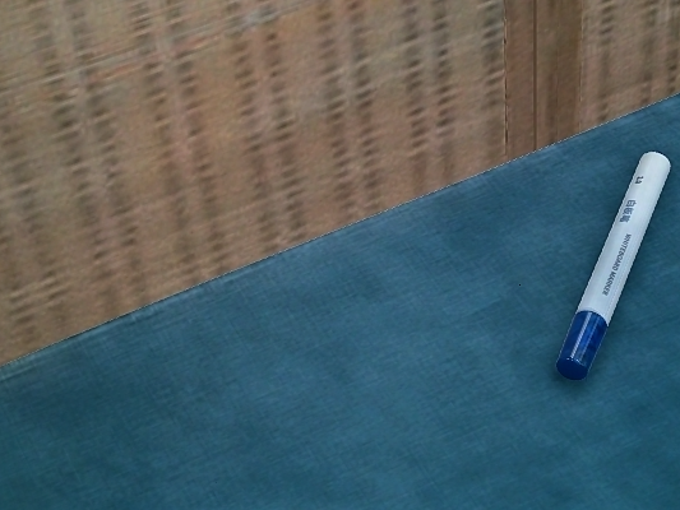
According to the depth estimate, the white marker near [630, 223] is 90cm from the camera.
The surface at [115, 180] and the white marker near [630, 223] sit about 53cm from each other.
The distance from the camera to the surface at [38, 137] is 128cm.
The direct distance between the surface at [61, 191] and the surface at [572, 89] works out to 41cm.
